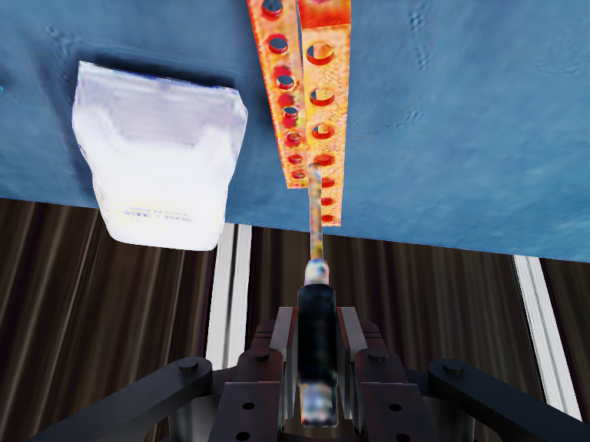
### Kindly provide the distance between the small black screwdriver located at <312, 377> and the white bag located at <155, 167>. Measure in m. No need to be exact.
0.22 m

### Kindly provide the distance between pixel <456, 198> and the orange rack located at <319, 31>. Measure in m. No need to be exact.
0.34 m

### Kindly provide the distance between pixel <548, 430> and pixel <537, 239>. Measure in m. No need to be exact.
0.54 m

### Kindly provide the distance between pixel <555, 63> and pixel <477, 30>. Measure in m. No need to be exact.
0.07 m

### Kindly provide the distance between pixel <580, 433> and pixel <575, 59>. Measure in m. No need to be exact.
0.29 m

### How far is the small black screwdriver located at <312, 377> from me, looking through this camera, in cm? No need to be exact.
14 cm

